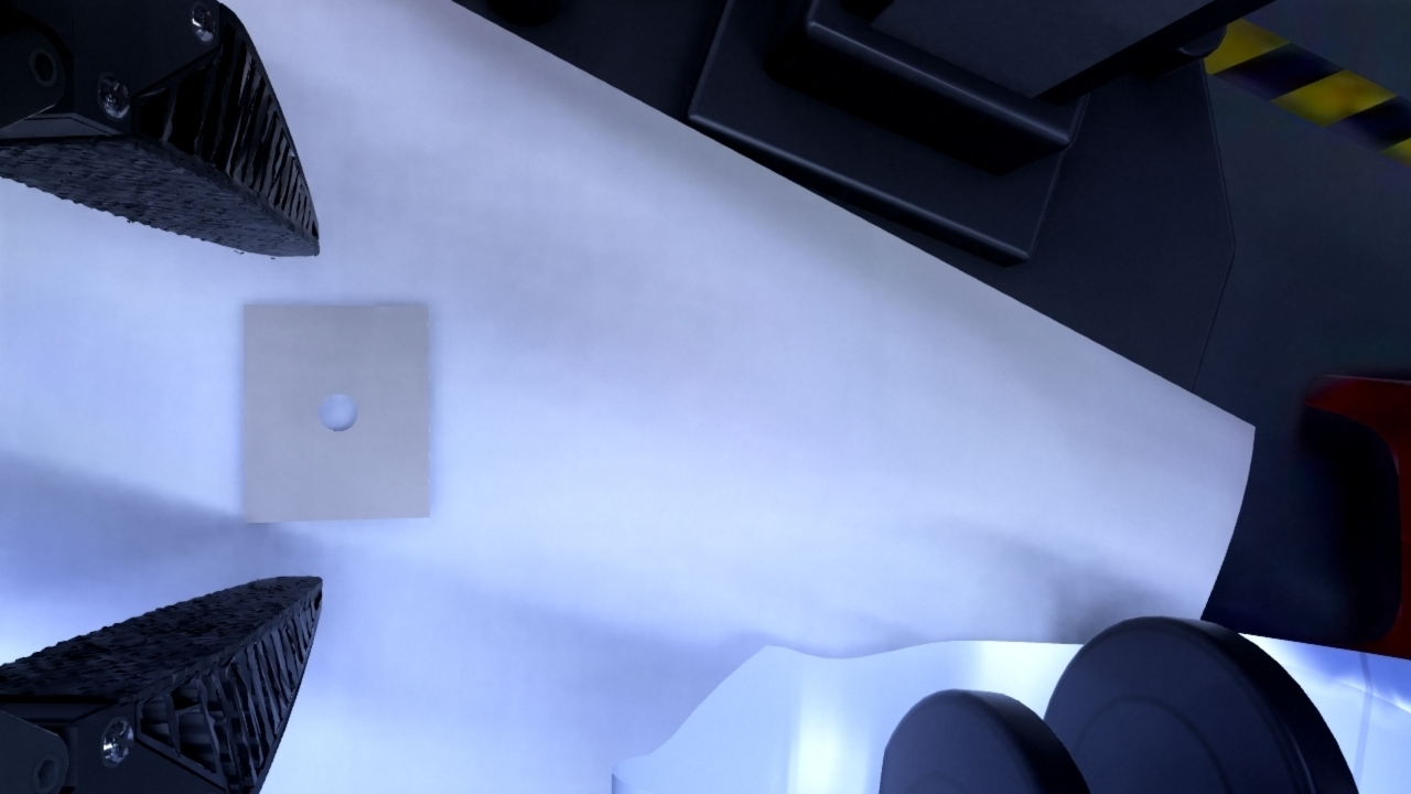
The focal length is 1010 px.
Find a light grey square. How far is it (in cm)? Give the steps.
Pixel: (281, 405)
Edges: (336, 305), (336, 520)
Apparent size = 520 - 305 = 215 px
Real size ≈ 4.5 cm
Distance from the camera = focal length · real size / apparent size = 1010 · 4.5 / 215 = 21.1 cm
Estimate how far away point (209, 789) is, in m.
0.14
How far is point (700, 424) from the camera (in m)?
0.23
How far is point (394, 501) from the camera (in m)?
0.22
